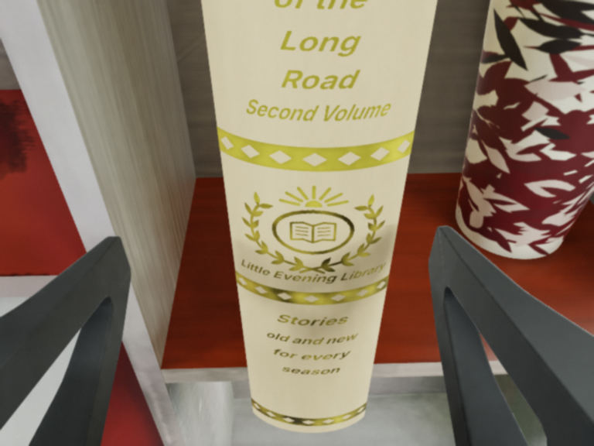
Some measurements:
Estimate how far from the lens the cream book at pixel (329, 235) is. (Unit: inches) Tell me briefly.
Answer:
Approximately 5.3 inches.
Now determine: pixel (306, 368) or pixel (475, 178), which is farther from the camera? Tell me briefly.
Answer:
Pixel (475, 178) is further.
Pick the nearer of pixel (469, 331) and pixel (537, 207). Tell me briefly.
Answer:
Pixel (469, 331), I think.
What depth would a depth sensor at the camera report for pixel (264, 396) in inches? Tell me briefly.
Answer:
Its depth is about 7.8 inches.
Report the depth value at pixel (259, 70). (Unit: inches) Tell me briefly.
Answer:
Roughly 4.2 inches from the viewpoint.
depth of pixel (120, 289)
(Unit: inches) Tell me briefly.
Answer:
Pixel (120, 289) sits about 5.0 inches away.
